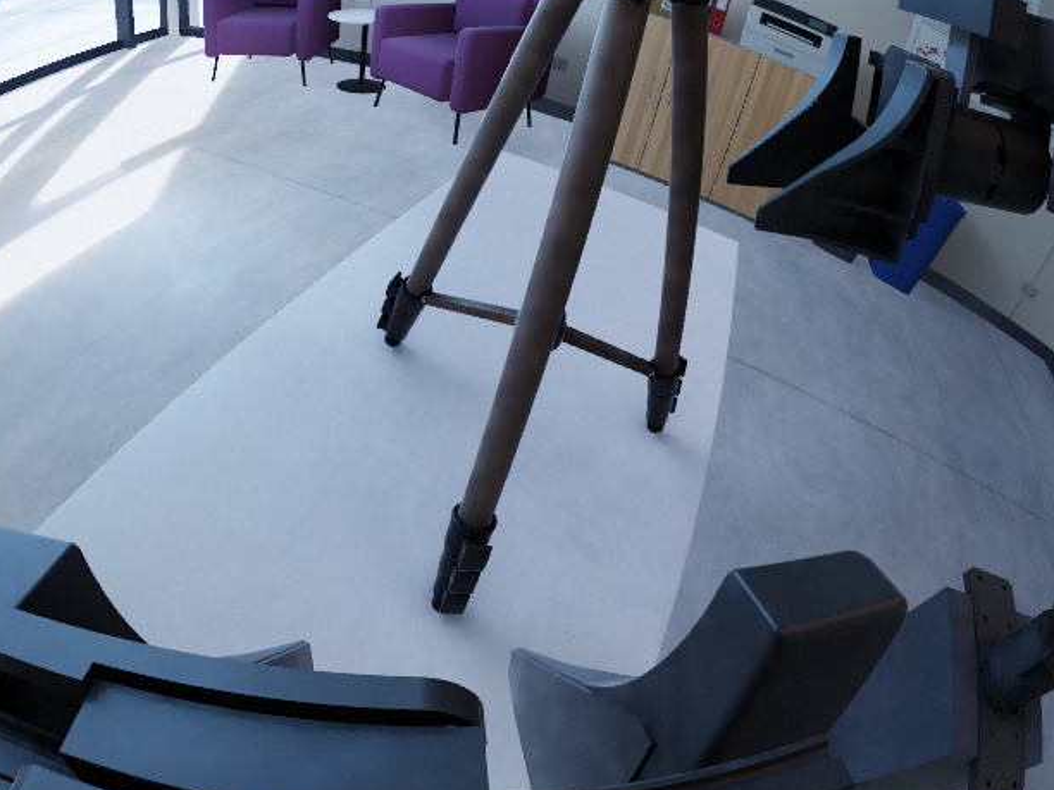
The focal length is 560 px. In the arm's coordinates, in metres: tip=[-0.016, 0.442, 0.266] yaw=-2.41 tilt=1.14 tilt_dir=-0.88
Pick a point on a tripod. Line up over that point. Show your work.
Tripod: at (629, 0)
Spot straight below the gripper: (390, 732)
Offset right in the picture ≈ 0.065 m
Offset up in the picture ≈ 0.178 m
Picture right, in the arm's axes = (cos(yaw), sin(yaw)) = (cos(-2.41), sin(-2.41)) = (-0.744, -0.668)
Picture up, in the arm's axes = (-sin(yaw), cos(yaw)) = (0.668, -0.744)
Move = offset right · picture right + offset up · picture up = 0.065 · (-0.744, -0.668) + 0.178 · (0.668, -0.744) = (0.071, -0.176) m
New position = tip + move = (-0.016, 0.442) + (0.071, -0.176) = (0.055, 0.266) m
Distance to move = √(0.071² + (-0.176)²) = 0.190 m
Already lined up (within 0.02 m)? 0.190 ≥ 0.02, so no
